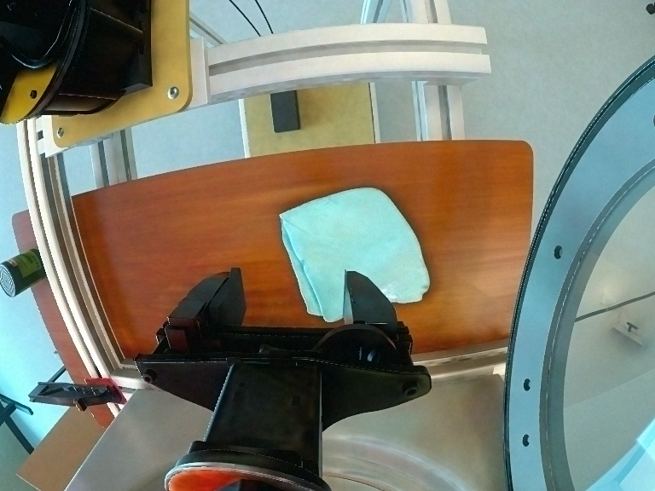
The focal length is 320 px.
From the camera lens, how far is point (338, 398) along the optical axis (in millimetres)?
95

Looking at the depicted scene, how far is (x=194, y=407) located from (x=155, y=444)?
0.055 meters

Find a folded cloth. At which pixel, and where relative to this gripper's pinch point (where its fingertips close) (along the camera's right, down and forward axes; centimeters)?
(308, 235), offset (0.1, -3.1, 9.7)

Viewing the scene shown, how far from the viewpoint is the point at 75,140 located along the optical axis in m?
0.190

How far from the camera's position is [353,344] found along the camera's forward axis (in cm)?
9.8

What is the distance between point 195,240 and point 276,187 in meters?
0.090

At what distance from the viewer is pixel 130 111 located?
0.605ft

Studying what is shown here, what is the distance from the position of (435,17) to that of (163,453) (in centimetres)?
44.8

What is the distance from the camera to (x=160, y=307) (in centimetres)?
29.2

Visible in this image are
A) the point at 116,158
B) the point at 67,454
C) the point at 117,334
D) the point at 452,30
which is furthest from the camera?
the point at 67,454

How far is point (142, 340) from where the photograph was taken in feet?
1.010

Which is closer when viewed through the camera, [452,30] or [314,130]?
[452,30]

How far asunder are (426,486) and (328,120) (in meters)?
0.802

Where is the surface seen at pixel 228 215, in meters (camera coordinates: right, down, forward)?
(-0.084, -0.026, 0.260)

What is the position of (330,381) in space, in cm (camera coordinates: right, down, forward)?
(0.1, 4.2, 9.3)

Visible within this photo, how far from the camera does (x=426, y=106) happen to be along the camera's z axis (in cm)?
24.5

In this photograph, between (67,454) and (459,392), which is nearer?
(459,392)

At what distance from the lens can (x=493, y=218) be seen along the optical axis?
0.252 meters
